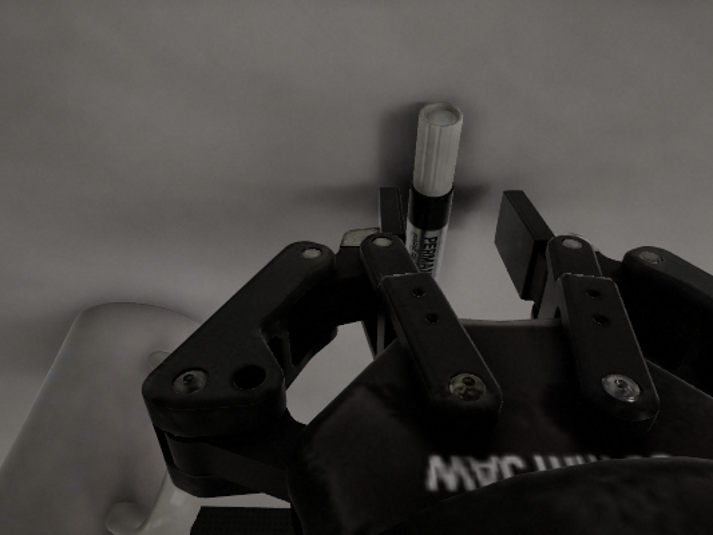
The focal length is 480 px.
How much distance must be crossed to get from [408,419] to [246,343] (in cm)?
3.4

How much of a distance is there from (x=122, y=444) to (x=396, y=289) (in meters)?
0.154

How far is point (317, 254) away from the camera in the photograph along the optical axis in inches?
4.81

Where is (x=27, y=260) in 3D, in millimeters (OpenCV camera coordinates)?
(-140, -3, 211)

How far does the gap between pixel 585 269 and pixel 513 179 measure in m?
0.064

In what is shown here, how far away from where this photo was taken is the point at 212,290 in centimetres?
22.9

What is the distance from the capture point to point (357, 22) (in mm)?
128

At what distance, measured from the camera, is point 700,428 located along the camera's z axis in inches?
3.08

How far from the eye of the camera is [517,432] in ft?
0.256

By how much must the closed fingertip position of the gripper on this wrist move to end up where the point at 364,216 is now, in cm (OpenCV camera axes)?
(-3.0, 0.0, 1.5)

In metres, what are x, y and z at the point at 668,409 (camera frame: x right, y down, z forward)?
(0.054, 0.025, 0.082)

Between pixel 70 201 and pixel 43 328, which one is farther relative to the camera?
pixel 43 328

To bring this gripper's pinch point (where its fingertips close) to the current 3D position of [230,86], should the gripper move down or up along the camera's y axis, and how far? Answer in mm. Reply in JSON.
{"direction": "up", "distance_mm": 34}

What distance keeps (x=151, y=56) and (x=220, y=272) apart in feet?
0.331

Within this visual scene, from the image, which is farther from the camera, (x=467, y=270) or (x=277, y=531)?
(x=277, y=531)

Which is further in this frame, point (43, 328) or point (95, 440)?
point (43, 328)

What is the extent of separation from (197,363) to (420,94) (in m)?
0.101

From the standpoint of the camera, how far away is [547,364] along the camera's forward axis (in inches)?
3.59

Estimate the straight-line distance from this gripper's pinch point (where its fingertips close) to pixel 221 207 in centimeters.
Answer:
8.5

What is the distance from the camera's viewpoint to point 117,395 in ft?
0.678

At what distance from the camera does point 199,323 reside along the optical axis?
0.829ft

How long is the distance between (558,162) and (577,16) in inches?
2.01

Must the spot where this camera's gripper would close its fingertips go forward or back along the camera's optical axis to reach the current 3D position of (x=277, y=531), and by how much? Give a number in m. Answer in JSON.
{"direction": "forward", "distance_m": 0.680}

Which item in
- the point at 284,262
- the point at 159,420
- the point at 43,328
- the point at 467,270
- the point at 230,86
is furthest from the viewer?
the point at 43,328

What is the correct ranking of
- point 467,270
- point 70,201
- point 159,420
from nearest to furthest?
point 159,420 → point 70,201 → point 467,270

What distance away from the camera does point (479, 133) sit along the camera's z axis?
156 millimetres

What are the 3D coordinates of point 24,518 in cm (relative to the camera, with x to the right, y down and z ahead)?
(-11.7, 8.8, 17.4)
